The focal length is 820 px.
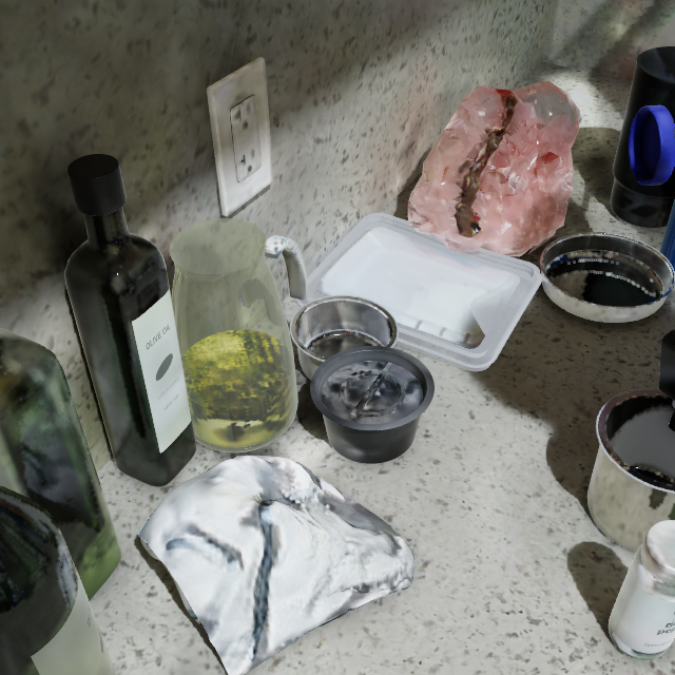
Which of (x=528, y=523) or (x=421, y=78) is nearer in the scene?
(x=528, y=523)

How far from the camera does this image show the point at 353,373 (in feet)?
2.241

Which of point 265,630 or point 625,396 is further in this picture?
point 625,396

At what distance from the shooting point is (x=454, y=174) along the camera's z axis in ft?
2.783

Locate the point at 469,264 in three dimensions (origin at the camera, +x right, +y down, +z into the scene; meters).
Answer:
(0.140, -0.077, 0.863)

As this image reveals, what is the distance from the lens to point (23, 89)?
0.489 metres

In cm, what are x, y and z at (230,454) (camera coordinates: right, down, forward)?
(-9.0, 9.8, 68.7)

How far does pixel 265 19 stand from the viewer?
66.3 cm

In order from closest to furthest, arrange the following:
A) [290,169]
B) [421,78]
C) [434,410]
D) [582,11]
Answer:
[434,410] < [290,169] < [421,78] < [582,11]

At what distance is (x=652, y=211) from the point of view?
2.986 feet

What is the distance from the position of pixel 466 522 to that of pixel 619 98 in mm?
809

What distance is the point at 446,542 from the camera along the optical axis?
61.6 centimetres

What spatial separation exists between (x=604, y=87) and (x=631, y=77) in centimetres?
5.0

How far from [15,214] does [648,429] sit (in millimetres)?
486

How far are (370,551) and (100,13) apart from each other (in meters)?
0.403

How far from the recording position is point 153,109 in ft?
1.929

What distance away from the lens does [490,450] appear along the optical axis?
684 mm
